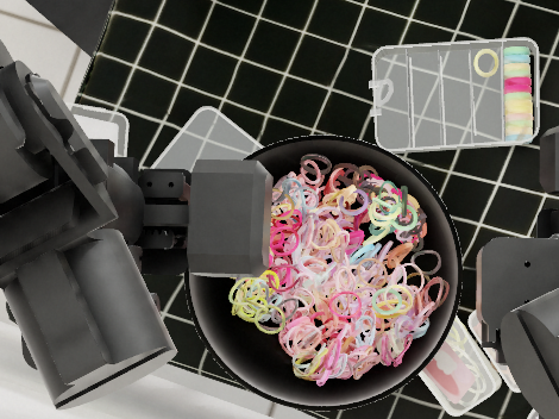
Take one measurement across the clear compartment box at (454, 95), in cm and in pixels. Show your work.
Physical span ≈ 7.9 cm
Edges: (451, 41), (458, 148)
Span in the image = √((458 − 451)² + (148 − 41)²) = 107 px
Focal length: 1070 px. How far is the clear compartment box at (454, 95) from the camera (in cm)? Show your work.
Distance = focal length × physical span ÷ span in the image = 1070 × 7.9 ÷ 107 = 79.0 cm
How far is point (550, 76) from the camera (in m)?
0.777
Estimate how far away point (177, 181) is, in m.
0.580
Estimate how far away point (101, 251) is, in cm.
45.8
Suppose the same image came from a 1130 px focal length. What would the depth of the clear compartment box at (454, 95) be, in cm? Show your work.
Distance = focal length × physical span ÷ span in the image = 1130 × 7.9 ÷ 107 = 83.4 cm
